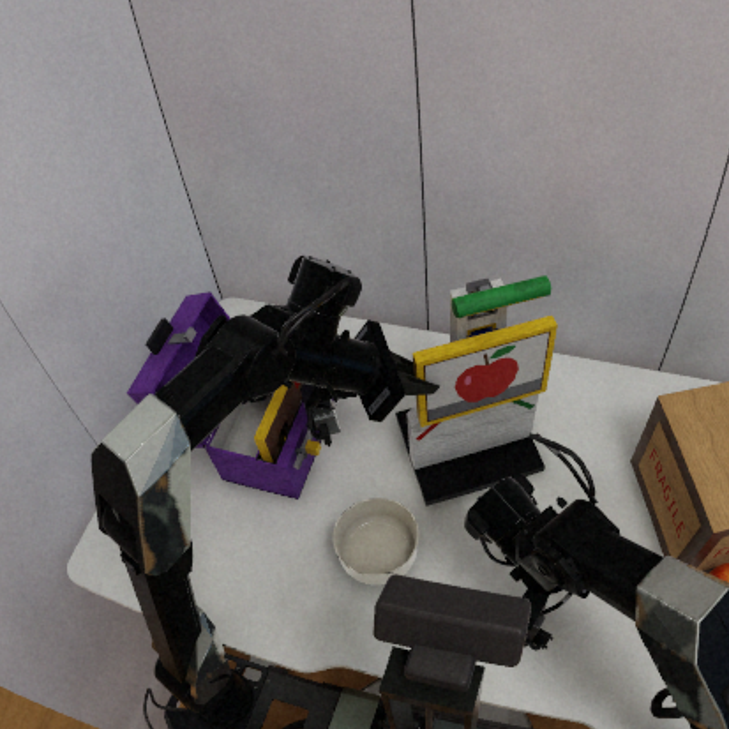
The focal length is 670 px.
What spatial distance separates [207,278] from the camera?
1.178 metres

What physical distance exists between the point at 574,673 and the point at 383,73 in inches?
31.24

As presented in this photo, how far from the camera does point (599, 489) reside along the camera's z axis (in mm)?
910

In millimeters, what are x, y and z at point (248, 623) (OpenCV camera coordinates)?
(-154, 347, 837)

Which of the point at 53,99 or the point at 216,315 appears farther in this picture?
the point at 216,315

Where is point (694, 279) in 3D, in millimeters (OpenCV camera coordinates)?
(473, -117, 870)

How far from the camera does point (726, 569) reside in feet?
2.427

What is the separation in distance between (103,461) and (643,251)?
73.4cm

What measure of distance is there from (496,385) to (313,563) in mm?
349

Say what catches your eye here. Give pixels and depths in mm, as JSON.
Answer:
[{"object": "crate", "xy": [706, 500], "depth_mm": 703}, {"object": "bowl", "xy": [387, 551], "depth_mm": 881}]

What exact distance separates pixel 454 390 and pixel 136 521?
0.406 m

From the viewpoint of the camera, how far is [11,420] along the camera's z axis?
78.0 centimetres

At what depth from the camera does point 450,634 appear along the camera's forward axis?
0.387 metres

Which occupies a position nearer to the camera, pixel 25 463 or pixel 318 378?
pixel 318 378

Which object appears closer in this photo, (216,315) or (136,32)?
(136,32)

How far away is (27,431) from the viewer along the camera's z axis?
812 mm

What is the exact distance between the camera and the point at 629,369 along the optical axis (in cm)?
103.5

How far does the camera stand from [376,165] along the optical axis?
0.905m
